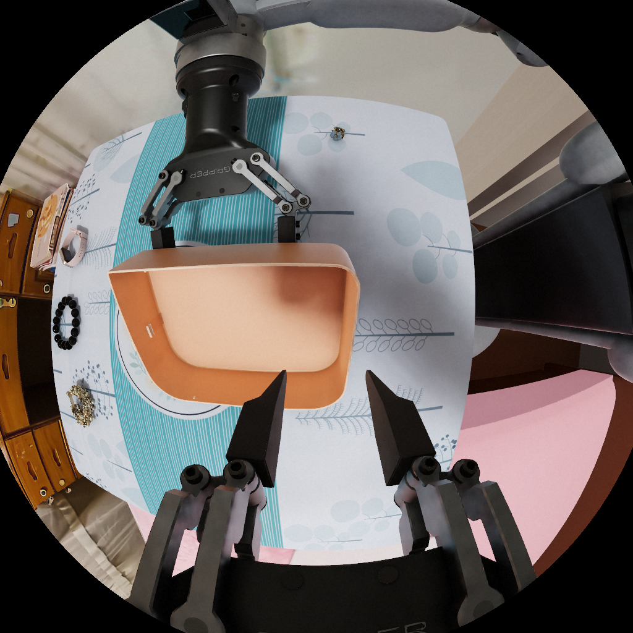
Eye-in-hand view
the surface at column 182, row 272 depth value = 17.4cm.
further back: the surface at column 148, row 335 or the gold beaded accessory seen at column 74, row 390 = The gold beaded accessory seen at column 74, row 390.
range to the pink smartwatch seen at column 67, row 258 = 21.4cm.
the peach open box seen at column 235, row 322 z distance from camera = 20.0cm.
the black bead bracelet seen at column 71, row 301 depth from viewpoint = 22.0cm.
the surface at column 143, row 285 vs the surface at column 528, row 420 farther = The surface at column 528, row 420.
